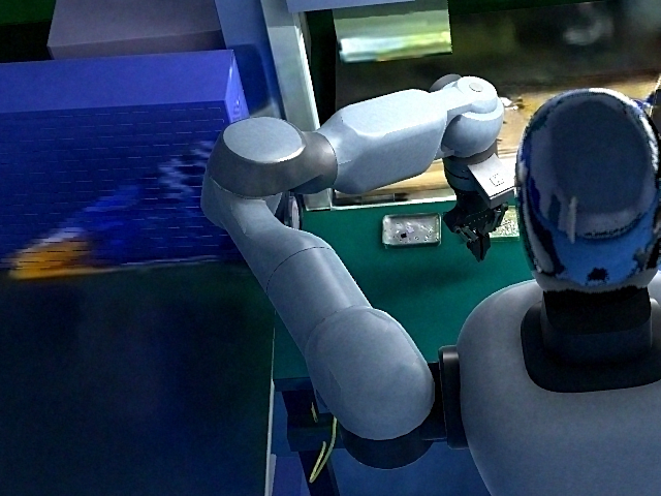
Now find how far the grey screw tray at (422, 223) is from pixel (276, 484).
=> 0.51 m or so.
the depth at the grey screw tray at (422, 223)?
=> Looks like 2.18 m.
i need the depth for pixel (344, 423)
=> The camera is 1.38 m from pixel (344, 423).
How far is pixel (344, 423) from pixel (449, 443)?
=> I get 0.11 m.
